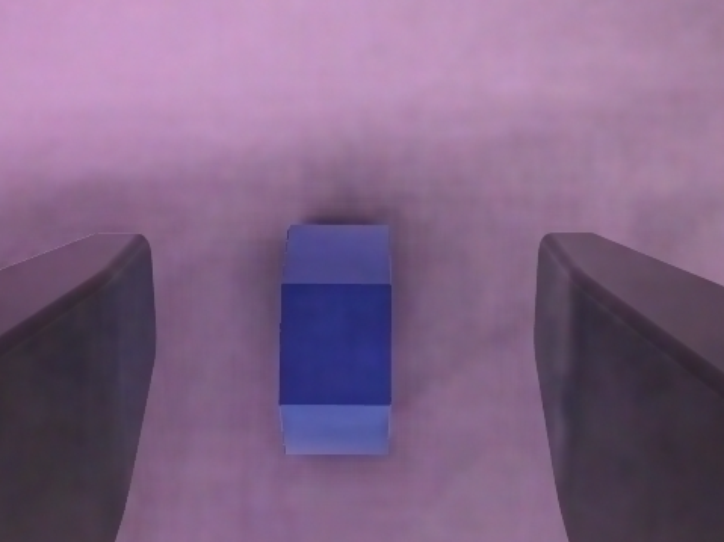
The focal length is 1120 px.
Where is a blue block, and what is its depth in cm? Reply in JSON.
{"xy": [354, 382], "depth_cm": 9.0}
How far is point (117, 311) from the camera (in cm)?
7.5
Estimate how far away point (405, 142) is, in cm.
11.9
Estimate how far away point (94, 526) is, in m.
0.072
